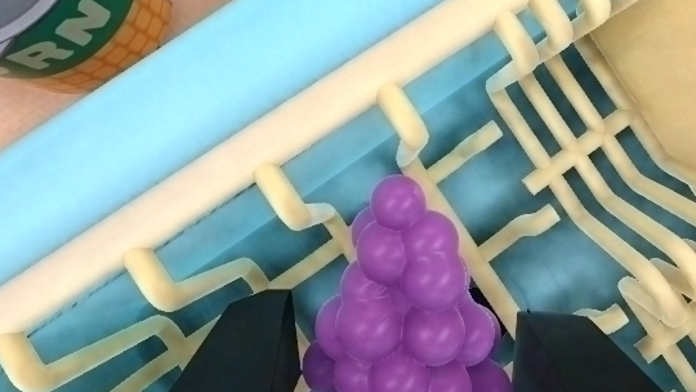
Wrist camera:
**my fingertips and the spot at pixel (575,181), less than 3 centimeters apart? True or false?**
false

